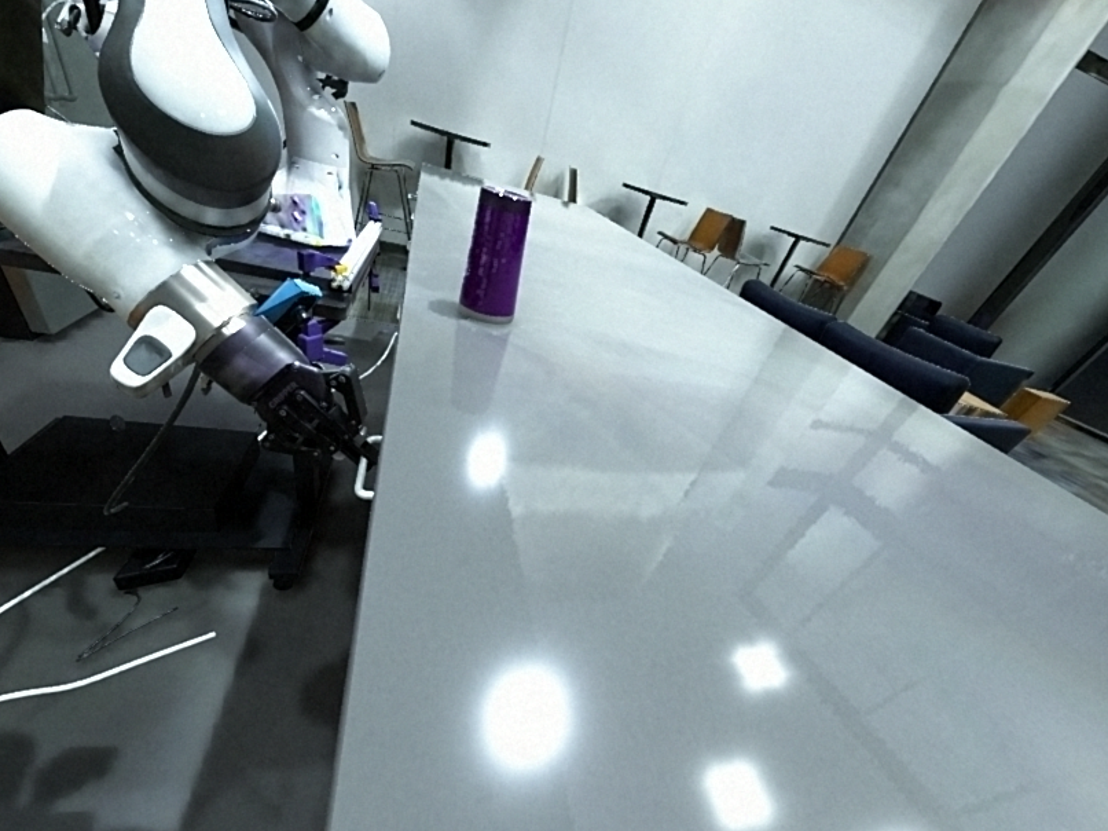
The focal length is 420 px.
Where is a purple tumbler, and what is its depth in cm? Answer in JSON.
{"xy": [488, 275], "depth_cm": 56.1}
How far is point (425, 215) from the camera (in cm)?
111.9
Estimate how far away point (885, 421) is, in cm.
68.3
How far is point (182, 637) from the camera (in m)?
1.014
